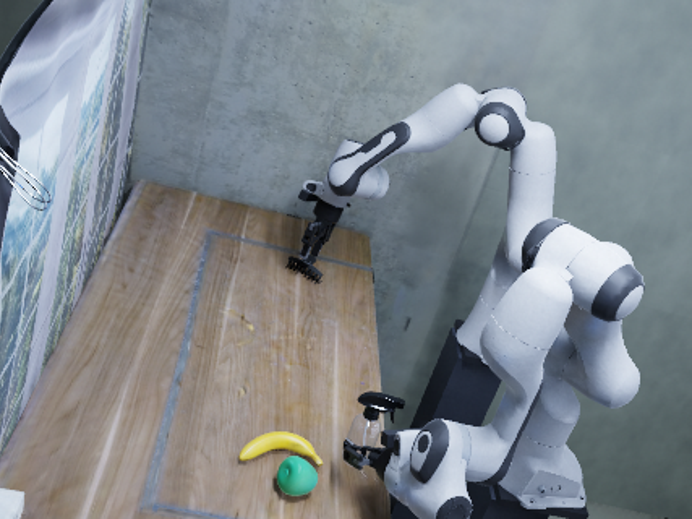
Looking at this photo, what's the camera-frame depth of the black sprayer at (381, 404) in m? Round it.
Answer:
1.7m.
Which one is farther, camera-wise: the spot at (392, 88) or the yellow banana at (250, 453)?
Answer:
The spot at (392, 88).
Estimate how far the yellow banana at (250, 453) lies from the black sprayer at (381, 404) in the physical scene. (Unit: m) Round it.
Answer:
0.3m.
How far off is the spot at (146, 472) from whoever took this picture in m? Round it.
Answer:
1.6m.
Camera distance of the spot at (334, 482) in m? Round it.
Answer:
1.7m.
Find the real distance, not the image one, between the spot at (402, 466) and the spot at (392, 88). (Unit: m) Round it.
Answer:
1.3m.
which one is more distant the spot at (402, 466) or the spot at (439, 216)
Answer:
The spot at (439, 216).
